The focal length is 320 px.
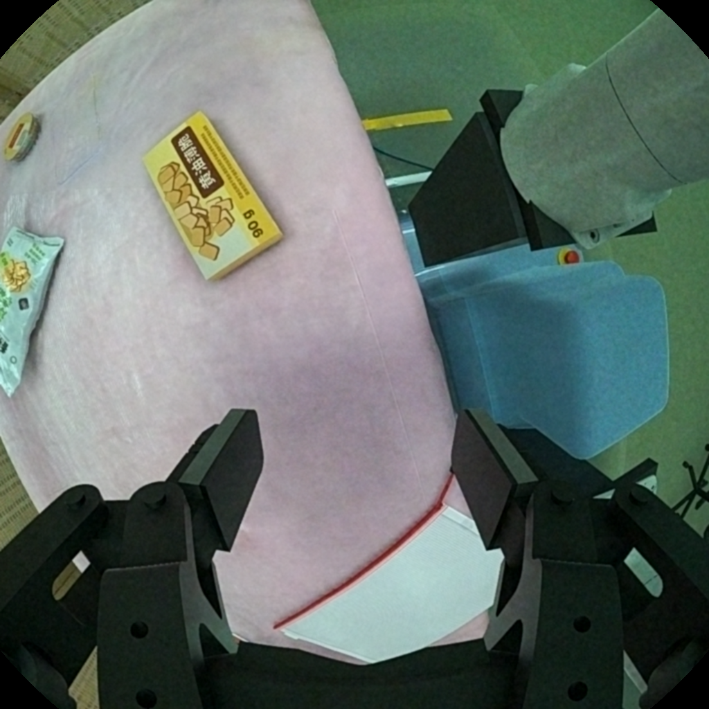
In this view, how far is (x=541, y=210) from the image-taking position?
238 mm

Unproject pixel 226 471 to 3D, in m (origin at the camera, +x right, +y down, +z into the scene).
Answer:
(-0.029, 0.027, 0.065)

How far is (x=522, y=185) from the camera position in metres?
0.232

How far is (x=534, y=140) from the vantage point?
19.2cm

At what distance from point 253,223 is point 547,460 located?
0.553m

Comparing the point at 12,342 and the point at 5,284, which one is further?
the point at 12,342

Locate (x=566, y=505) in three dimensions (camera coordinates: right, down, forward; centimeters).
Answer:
(3.9, 2.8, 4.5)

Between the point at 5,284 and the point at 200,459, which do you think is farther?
the point at 5,284

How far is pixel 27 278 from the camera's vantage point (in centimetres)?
22.2

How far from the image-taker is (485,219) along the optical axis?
0.319 m

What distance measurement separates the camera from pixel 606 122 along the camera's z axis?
0.389 ft

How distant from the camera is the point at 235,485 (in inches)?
2.77

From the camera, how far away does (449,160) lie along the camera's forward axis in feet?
1.142

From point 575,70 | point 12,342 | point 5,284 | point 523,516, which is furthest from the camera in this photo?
point 12,342

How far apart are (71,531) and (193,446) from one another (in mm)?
41

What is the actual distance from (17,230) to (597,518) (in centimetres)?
54.5

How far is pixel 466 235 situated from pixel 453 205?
0.158 feet

